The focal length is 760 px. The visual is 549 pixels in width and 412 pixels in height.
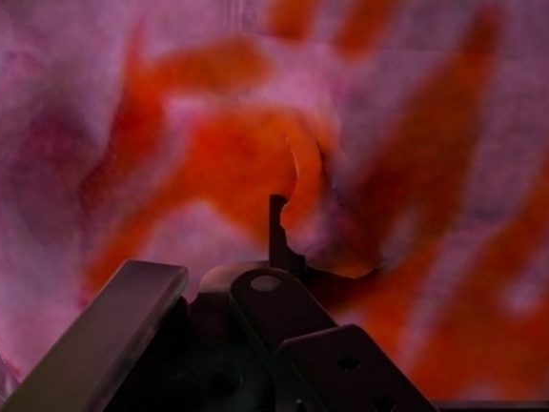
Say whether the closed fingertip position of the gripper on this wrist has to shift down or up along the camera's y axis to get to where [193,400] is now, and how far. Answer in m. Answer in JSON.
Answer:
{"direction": "down", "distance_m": 0.026}

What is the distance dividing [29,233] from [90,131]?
0.028 m

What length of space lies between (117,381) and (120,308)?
0.015 m

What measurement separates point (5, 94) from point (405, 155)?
0.286 ft

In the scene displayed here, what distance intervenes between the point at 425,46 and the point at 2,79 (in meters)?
0.092

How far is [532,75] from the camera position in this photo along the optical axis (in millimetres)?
154

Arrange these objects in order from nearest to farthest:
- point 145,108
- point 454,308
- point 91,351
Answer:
1. point 91,351
2. point 454,308
3. point 145,108

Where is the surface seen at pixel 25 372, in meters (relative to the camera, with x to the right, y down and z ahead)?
(-0.054, 0.036, 0.166)

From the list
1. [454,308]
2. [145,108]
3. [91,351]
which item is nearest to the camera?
[91,351]

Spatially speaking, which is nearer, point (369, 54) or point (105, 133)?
point (369, 54)

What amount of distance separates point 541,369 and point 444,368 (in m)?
0.021

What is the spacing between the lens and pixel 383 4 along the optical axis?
152 millimetres

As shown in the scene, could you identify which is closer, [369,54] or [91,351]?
[91,351]

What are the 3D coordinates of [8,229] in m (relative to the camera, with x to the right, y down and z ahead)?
(-0.056, 0.005, 0.160)

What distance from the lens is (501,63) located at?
15.5 cm

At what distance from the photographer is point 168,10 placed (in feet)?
0.536

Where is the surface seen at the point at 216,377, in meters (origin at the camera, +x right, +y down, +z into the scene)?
(-0.009, 0.028, 0.126)

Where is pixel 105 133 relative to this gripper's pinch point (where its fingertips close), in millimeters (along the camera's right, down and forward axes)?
(-71, -22, 2)

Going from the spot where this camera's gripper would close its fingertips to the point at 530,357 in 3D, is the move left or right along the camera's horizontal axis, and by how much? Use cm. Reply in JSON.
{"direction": "right", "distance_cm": 1.9}

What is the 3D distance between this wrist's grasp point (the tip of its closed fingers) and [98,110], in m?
0.077

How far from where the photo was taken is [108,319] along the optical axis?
0.107m

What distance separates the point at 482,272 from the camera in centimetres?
15.2

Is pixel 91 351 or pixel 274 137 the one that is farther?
pixel 274 137

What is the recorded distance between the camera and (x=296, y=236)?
137 millimetres

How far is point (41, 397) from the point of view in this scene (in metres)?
0.092

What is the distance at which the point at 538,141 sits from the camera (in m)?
0.160
